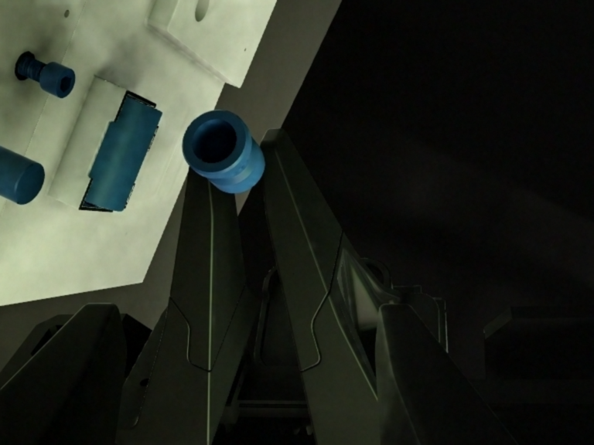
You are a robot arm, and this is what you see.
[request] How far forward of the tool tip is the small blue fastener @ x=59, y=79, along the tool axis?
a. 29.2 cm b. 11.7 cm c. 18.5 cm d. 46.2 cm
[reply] c
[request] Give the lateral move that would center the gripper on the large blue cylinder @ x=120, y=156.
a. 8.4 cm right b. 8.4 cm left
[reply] b
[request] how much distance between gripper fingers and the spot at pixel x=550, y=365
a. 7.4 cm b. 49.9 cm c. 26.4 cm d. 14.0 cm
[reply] d
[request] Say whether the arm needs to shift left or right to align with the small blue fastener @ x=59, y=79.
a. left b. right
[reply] a
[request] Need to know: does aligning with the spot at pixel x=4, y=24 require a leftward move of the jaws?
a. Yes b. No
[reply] a
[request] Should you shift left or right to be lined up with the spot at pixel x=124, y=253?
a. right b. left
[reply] b
